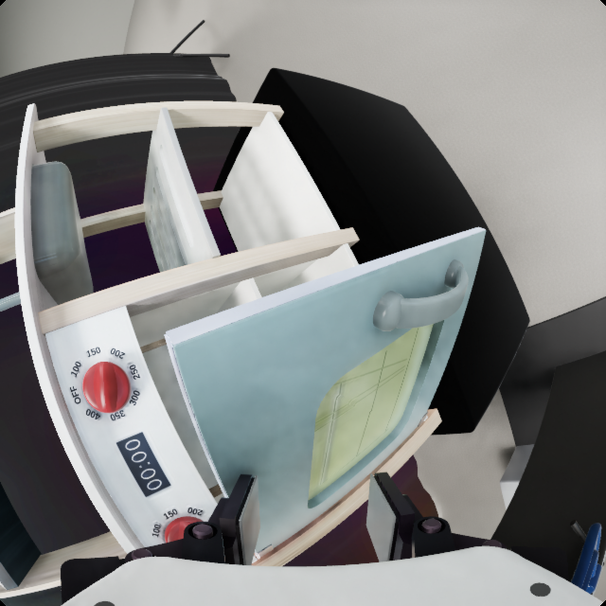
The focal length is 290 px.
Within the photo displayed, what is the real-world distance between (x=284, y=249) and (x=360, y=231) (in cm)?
11.8

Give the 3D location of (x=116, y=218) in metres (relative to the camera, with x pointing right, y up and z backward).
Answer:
(-0.335, 0.153, -0.438)

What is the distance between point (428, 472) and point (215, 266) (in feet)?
3.722

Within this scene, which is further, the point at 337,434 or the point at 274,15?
the point at 274,15

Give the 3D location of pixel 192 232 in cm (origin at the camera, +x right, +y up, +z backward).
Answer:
(-11.4, 7.3, -28.2)

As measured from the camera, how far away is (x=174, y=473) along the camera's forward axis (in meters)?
0.185

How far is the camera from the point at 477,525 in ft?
2.574

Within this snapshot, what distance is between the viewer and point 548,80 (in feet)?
1.071

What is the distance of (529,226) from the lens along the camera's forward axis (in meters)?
0.499

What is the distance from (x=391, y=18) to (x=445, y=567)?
1003mm

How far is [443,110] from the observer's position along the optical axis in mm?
553

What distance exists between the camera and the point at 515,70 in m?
0.373

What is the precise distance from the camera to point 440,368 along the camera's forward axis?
10.76 inches

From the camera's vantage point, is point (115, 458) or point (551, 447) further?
point (551, 447)

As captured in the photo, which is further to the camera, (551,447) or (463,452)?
(463,452)

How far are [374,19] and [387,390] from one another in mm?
971

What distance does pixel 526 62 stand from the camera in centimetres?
34.3

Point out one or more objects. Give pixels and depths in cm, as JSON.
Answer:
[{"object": "oven door", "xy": [294, 401], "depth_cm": 11.6}, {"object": "red stove knob", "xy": [104, 394], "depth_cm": 16.6}]
